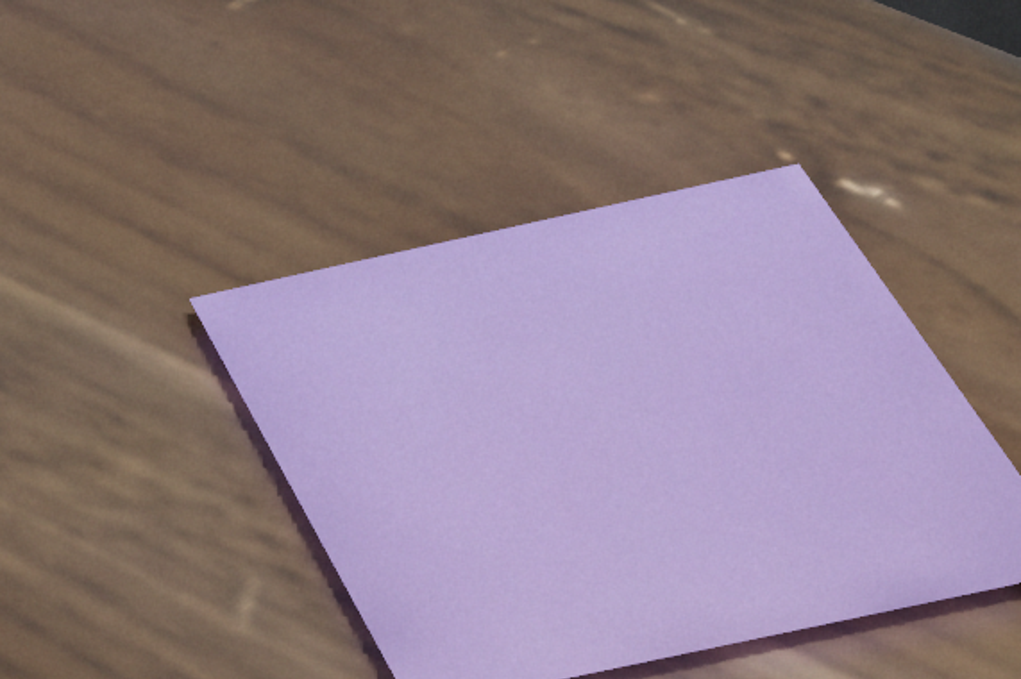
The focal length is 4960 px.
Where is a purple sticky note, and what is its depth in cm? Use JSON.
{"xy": [523, 449], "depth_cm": 53.5}
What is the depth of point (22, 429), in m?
0.544
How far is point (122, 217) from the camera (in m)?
0.576
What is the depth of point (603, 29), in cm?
60.5
